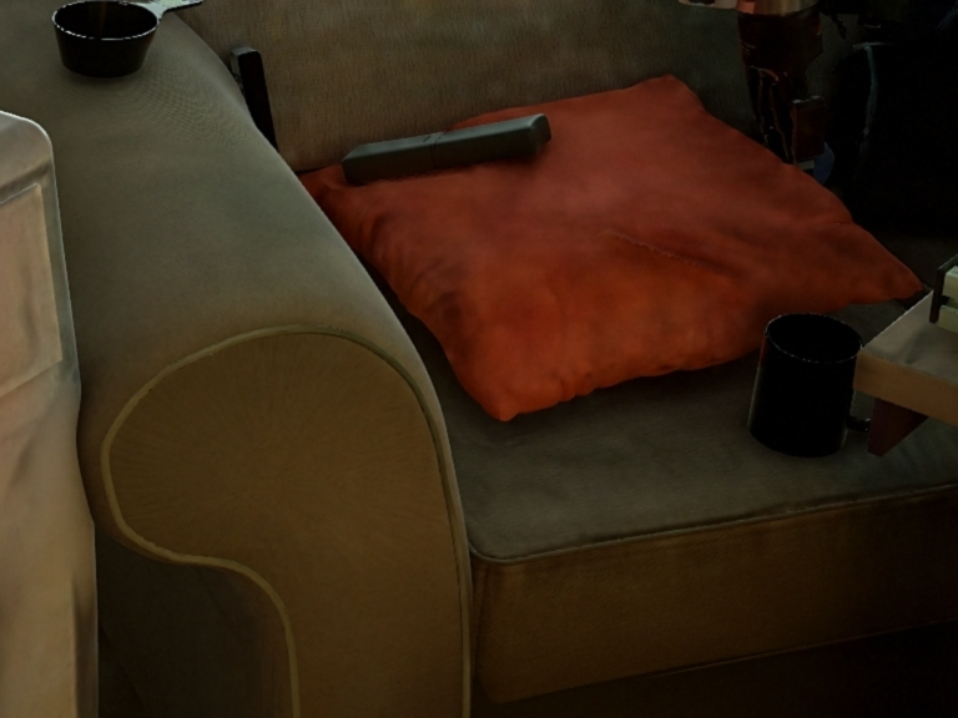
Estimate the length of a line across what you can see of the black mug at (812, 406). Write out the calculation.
Actual size ≈ 12.1 cm
Edge pixels: (803, 457), (829, 316)
Size in pixels = √((829 - 803)² + (457 - 316)²) = 143 px
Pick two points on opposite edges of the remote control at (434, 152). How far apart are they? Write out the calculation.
Actual size ≈ 19.3 cm
Edge pixels: (341, 168), (551, 132)
Size in pixels = √((551 - 341)² + (168 - 132)²) = 213 px
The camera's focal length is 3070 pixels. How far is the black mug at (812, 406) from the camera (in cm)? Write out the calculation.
Distance = focal length · actual size / size in pixels = 3070 · 12.1 / 143 = 259.8 cm
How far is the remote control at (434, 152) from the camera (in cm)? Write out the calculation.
Distance = focal length · actual size / size in pixels = 3070 · 19.3 / 213 = 278.2 cm
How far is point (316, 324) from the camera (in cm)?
224.1
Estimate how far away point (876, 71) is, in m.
2.880
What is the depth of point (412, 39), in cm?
282.2
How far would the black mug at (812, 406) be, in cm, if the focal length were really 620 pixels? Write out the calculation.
Distance = focal length · actual size / size in pixels = 620 · 12.1 / 143 = 52.5 cm
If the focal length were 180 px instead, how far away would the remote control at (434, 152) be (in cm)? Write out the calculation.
Distance = focal length · actual size / size in pixels = 180 · 19.3 / 213 = 16.3 cm
